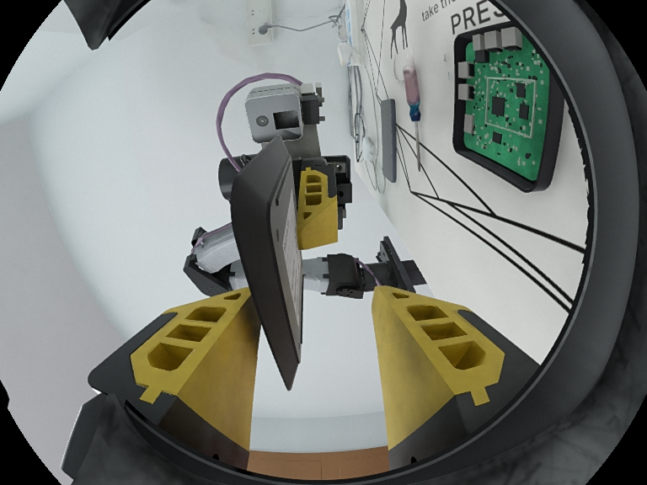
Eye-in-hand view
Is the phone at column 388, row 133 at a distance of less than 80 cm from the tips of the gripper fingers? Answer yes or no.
yes
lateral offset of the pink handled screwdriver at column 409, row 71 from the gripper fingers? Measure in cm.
right: 12.1 cm
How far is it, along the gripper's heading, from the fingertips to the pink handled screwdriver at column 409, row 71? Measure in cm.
26.7 cm
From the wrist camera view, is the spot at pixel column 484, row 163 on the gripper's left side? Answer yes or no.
no
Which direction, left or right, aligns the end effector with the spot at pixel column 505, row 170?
right
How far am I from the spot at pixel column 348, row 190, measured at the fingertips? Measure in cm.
13.8 cm
